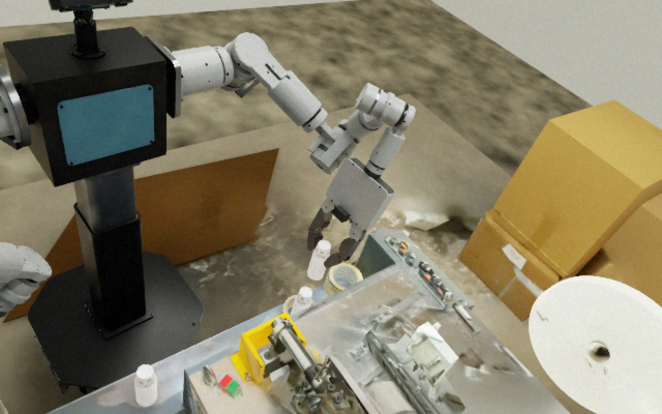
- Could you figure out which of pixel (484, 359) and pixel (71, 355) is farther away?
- Pixel (71, 355) is the farther one.
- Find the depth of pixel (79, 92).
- 40.6 in.
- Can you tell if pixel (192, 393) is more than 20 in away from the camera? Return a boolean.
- True
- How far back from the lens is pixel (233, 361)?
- 43.1 in from the camera.
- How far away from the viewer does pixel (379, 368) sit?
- 45.1 in or so.
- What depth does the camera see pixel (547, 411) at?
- 46.8 in or so.
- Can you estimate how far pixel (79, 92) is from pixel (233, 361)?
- roughly 26.4 in
